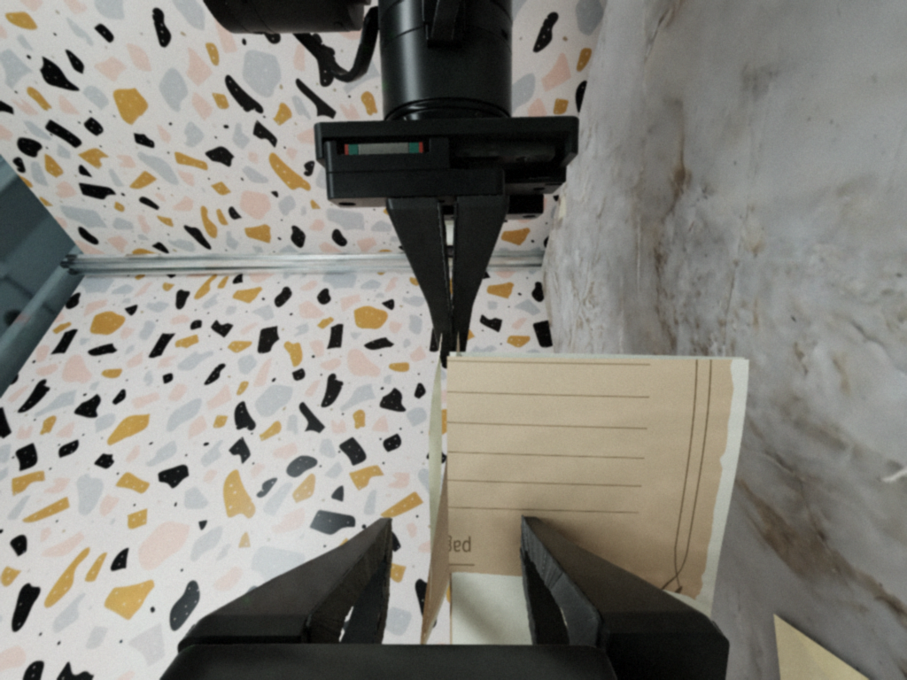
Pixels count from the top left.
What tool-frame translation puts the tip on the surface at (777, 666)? Right: 16.4 centimetres, then down: 10.4 centimetres, then forward: 4.4 centimetres
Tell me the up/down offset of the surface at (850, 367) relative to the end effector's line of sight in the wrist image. Up: 5.5 centimetres
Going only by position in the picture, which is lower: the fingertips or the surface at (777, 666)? The surface at (777, 666)
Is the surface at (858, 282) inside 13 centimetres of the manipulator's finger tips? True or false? False
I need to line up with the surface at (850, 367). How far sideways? Right: 16.3 centimetres
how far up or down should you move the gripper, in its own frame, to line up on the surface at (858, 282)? Up: 9.0 centimetres
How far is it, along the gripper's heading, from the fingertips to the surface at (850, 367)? 3.0 centimetres
